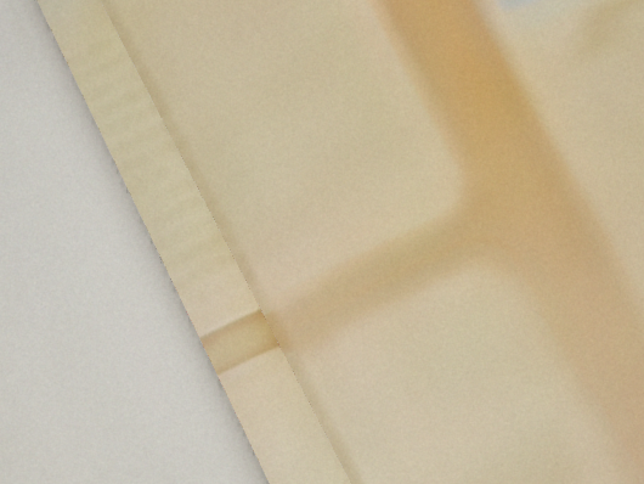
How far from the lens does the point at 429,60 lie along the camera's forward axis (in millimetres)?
442

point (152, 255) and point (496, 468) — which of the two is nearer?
point (496, 468)

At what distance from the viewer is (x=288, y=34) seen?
1.464 ft

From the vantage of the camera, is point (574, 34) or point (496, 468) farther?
point (574, 34)

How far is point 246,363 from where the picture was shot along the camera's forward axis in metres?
0.422

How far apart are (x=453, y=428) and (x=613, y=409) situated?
0.097 ft

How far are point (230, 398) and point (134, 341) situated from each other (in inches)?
0.90

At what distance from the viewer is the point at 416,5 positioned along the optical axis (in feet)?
1.466

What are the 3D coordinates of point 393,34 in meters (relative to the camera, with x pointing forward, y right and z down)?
(0.445, 0.014, -0.041)

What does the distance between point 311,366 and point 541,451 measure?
46 millimetres

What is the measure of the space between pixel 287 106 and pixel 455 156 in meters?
0.035

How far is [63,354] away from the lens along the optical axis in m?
0.427

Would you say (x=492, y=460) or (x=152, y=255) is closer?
(x=492, y=460)

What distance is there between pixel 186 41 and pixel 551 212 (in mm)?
81

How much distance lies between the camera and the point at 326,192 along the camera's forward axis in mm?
433

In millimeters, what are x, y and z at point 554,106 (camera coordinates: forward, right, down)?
(436, 45, -26)

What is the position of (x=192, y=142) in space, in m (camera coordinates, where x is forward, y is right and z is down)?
(0.439, -0.025, -0.019)

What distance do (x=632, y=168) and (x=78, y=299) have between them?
0.110m

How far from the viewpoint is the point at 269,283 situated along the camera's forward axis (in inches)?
16.79

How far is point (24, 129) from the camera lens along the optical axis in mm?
447

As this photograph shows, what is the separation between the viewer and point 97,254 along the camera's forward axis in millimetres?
436
